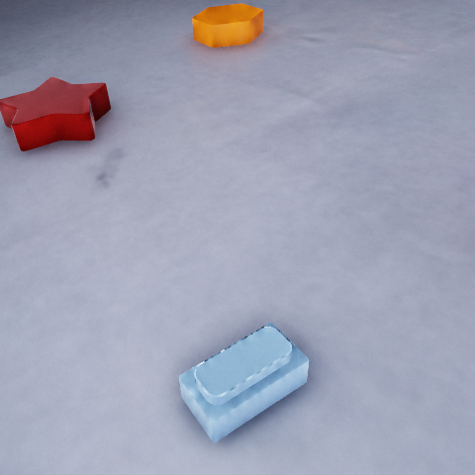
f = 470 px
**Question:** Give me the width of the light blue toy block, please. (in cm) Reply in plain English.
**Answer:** The light blue toy block has a width of 1.9 cm.

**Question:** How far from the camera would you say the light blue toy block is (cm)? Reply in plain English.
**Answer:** The depth at the light blue toy block is 11.6 cm.

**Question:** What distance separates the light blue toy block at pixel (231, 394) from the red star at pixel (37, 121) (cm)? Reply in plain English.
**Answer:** The distance from the light blue toy block at pixel (231, 394) to the red star at pixel (37, 121) is 18.2 cm.

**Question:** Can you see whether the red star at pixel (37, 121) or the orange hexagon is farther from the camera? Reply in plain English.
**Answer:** Comparing the orange hexagon and the red star at pixel (37, 121), the more distant object is the orange hexagon.

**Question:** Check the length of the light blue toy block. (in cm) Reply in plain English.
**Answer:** At full length, the light blue toy block measures close to 3.2 cm.

